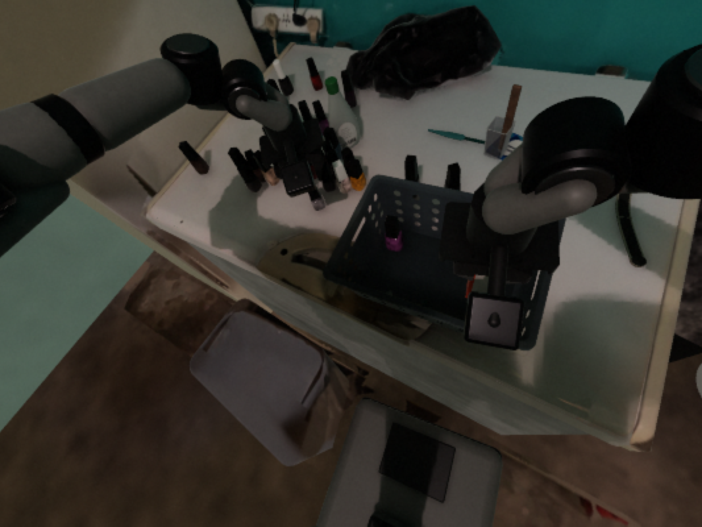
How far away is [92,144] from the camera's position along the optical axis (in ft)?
1.038

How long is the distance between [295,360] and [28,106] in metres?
0.802

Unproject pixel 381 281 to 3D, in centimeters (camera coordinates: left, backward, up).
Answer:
(-5.2, -55.1, -3.0)

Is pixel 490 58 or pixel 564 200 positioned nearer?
pixel 564 200

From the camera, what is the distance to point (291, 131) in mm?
478

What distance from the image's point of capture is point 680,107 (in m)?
0.159

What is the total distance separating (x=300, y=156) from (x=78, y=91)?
0.899 feet

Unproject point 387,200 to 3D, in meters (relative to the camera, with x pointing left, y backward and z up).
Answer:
(-0.063, -0.547, 0.105)

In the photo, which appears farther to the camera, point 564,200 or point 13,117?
point 13,117

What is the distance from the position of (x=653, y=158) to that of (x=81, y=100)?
17.72 inches

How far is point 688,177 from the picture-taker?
0.177 metres

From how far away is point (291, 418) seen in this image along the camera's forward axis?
0.885 metres

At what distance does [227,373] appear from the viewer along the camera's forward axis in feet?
3.224

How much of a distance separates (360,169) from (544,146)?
17.21 inches

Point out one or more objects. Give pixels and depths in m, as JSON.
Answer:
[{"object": "white power strip", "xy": [298, 20], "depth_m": 0.903}, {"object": "curved nail file", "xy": [634, 257], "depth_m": 0.482}, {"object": "black plastic bag", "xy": [415, 38], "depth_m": 0.672}, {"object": "pale green bottle", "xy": [336, 116], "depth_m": 0.637}]

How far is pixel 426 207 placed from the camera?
0.519 m

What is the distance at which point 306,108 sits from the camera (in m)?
0.687

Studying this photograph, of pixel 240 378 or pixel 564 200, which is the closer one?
pixel 564 200
